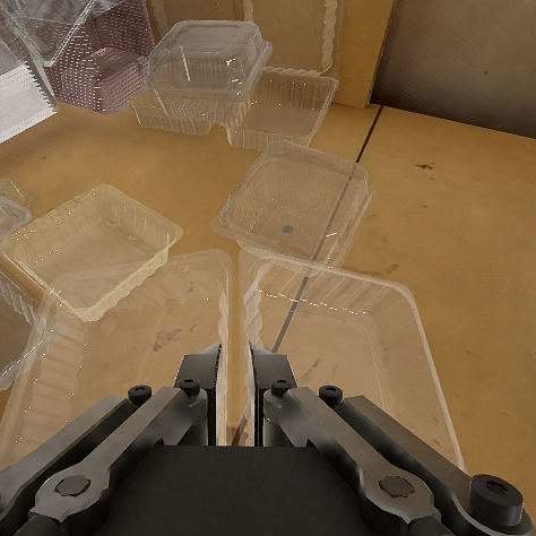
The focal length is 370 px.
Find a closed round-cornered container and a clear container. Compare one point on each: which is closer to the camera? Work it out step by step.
Closed round-cornered container: pixel (314, 213), depth ≈ 25.0 cm
Clear container: pixel (16, 197), depth ≈ 33.5 cm
Depths: 25.0 < 33.5
Answer: closed round-cornered container
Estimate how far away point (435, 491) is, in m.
0.061
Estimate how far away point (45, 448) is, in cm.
6.8
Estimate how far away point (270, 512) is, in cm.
6.2
